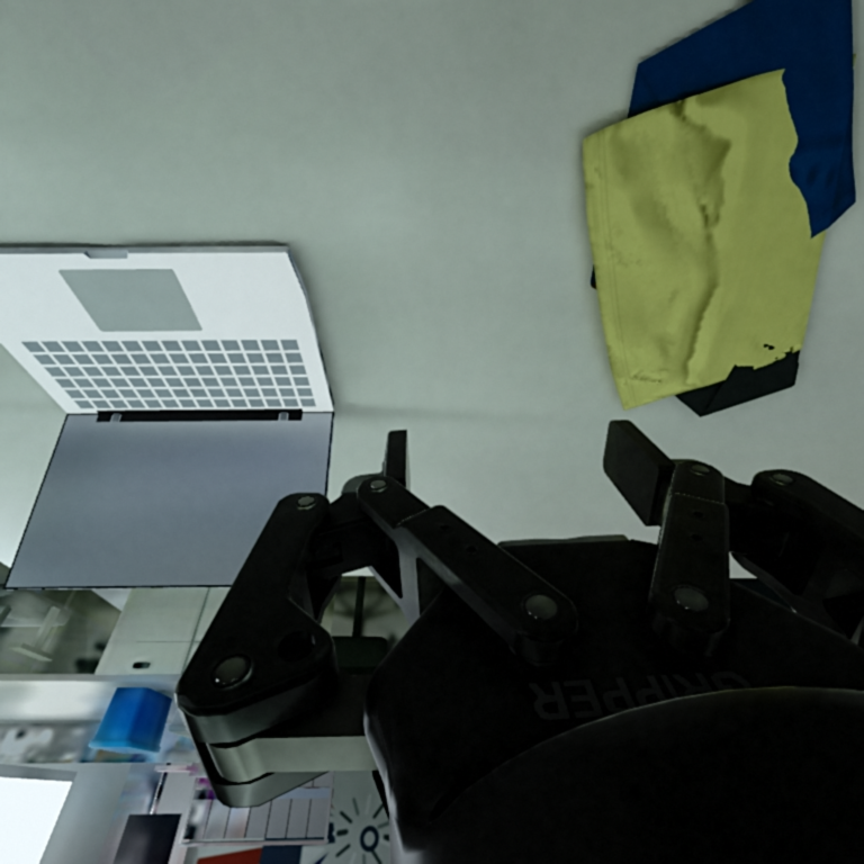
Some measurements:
In which direction and by how much should the end effector translate sideways to align with the yellow cloth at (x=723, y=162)? right: 24.9 cm
Which way is the spot at (x=204, y=83) from the fingertips, left or right, and how far? left: 20.6 cm
With 50 cm more along my pointing direction, would I still be short of the yellow cloth? no
If I'm looking through this camera, how far away is the spot at (x=204, y=83)? ~36.0 cm
